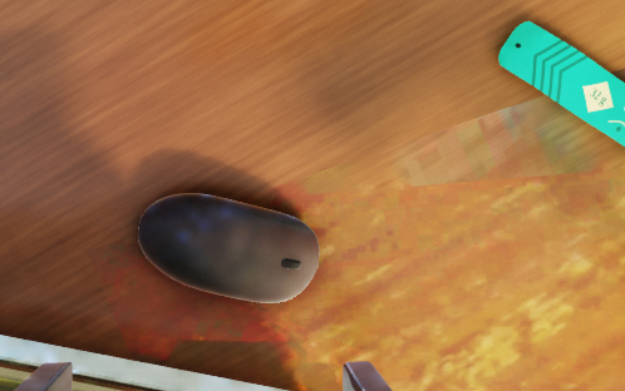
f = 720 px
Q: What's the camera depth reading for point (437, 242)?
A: About 19.6 in
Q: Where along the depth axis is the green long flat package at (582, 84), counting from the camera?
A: About 18.2 in
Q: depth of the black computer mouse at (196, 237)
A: About 17.8 in
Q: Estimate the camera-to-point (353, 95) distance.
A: About 18.2 in
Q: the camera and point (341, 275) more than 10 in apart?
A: Yes
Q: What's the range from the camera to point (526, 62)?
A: About 18.0 in
